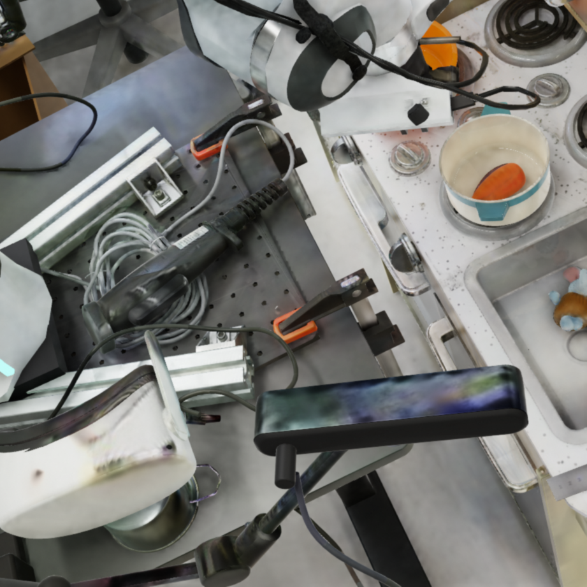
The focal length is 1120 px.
1. how wide is the stove knob at (407, 158), more than 0.07 feet?
Yes.
2. Camera-to-orange toy carrot range? Round it. Don't use digits.
Four feet.
3. distance from the cream container at (492, 148) to the white curved shell at (115, 456)? Round it. Don't use digits.
Two feet.
